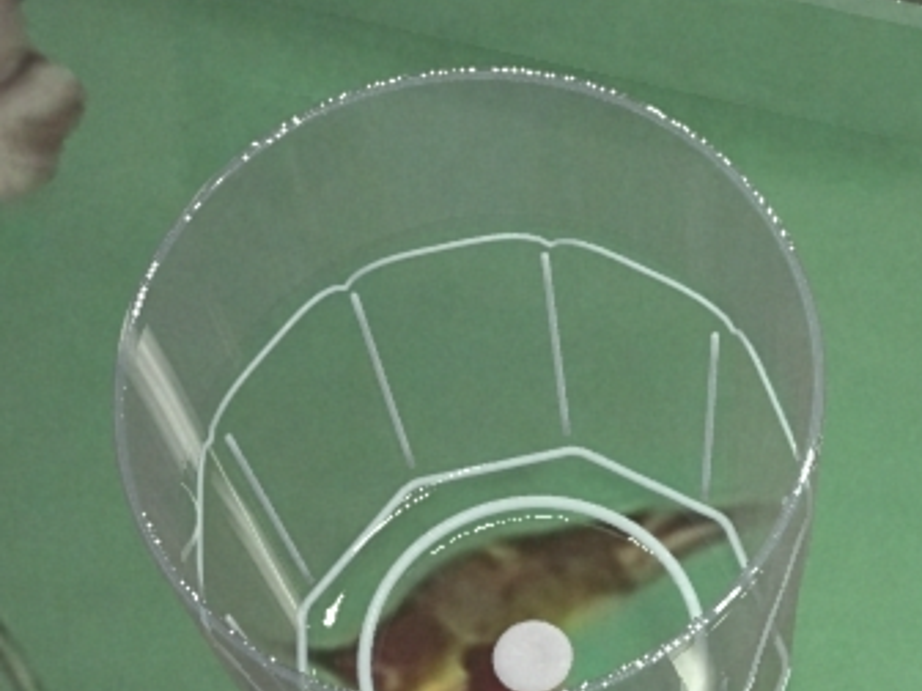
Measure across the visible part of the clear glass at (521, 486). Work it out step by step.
Real size ≈ 8.2 cm
Endpoints: (112, 438), (812, 520)
Size in the image = √((812 - 112)² + (520 - 438)²) = 705 px
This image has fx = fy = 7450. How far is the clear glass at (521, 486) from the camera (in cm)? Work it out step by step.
Distance = focal length × real size / size in the image = 7450 × 8.2 / 705 = 86.7 cm
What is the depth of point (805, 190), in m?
0.969
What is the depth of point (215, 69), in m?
0.978
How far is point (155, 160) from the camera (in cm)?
97.3
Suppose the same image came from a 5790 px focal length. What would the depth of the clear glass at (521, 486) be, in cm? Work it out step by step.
Distance = focal length × real size / size in the image = 5790 × 8.2 / 705 = 67.3 cm
